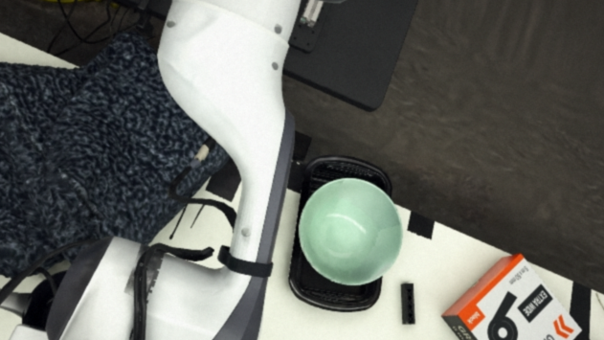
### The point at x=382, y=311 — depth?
~46.7 inches

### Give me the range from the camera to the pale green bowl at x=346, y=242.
~46.9 inches

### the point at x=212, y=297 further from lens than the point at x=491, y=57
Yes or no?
No

